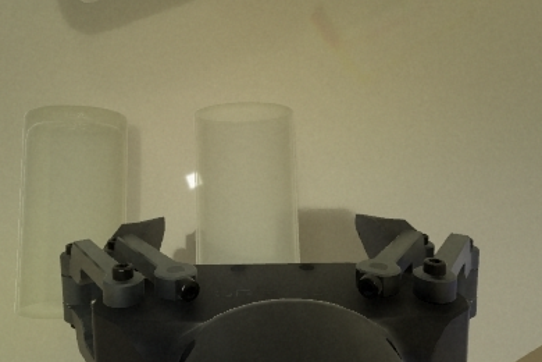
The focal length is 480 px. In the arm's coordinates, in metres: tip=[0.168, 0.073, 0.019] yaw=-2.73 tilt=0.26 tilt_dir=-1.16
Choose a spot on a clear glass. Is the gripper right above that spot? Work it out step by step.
Clear glass: at (264, 201)
Going straight down, the gripper lands at: (255, 216)
Gap right in the image ≈ 0.006 m
Gap up in the image ≈ 0.008 m
Image right, in the arm's axes = (cos(yaw), sin(yaw)) = (cos(-2.73), sin(-2.73)) = (-0.916, -0.400)
Image up, in the arm's axes = (-sin(yaw), cos(yaw)) = (0.400, -0.916)
Move = gap right × image right + gap up × image up = 0.006 × (-0.916, -0.400) + 0.008 × (0.400, -0.916) = (-0.002, -0.010) m
New position = tip + move = (0.168, 0.073) + (-0.002, -0.010) = (0.166, 0.063) m
Distance to move = √((-0.002)² + (-0.010)²) = 0.010 m
Lined up (within 0.02 m)? 0.010 < 0.02, so yes
